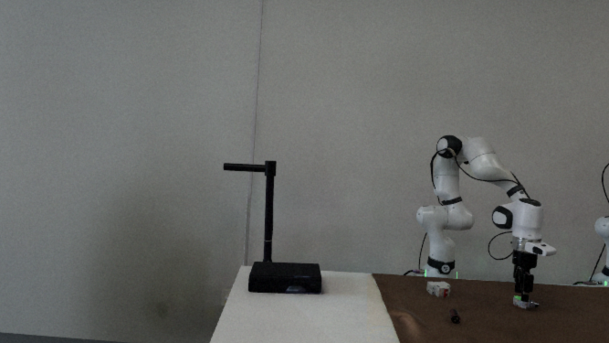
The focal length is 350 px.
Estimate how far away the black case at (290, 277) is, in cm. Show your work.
Physical span: about 26.5 cm
Edges: (249, 276), (321, 279)
Span in pixels = sqrt((321 - 249)^2 + (279 - 276)^2) = 72 px
Depth = focal length * physical span / span in pixels = 350 * 26.5 / 72 = 128.8 cm
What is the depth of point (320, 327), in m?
1.061
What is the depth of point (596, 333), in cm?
110.1
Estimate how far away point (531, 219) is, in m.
1.208
